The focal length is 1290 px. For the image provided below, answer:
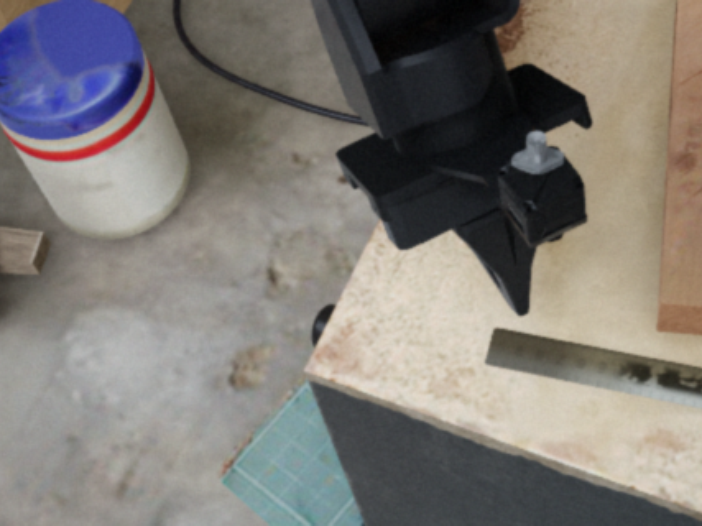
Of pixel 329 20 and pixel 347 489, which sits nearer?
pixel 329 20

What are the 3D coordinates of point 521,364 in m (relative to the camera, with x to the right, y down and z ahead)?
(0.082, 0.049, 0.617)

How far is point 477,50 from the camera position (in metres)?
0.52

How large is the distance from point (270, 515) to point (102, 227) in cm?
29.5

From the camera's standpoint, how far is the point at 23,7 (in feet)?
3.62

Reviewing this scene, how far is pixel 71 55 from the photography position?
0.99m

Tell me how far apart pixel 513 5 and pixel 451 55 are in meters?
0.04

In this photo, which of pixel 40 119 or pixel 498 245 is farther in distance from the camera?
pixel 40 119

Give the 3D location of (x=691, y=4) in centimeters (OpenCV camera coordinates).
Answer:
(17.9, -13.6, 67.6)

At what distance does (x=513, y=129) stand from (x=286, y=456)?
1.607 ft

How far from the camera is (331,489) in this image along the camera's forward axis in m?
0.95

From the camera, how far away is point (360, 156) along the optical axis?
578mm

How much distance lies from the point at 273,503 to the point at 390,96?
1.639ft

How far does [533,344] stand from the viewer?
621 millimetres

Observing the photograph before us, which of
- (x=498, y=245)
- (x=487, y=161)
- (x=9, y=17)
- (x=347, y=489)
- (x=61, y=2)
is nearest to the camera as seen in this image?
(x=487, y=161)

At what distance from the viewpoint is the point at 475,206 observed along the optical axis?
0.55 metres

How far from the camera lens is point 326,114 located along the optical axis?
44.87 inches
